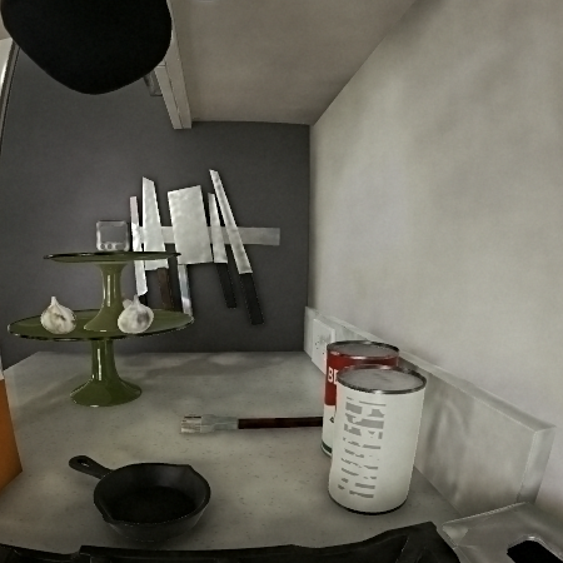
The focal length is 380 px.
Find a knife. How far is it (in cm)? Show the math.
Location: (219, 248)
Edges: (208, 202), (230, 307)
Size in pixels = √((230 - 208)² + (307 - 202)²) = 107 px
Real size ≈ 23.2 cm
Distance from the camera = focal length × real size / size in pixels = 380 × 23.2 / 107 = 82.4 cm
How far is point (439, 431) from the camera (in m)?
0.310
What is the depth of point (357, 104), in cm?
53.8
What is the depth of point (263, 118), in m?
0.763
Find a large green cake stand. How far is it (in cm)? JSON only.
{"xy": [108, 385], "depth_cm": 52.6}
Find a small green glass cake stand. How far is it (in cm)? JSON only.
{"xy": [109, 290], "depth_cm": 52.0}
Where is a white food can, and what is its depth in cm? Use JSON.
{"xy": [370, 408], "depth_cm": 26.9}
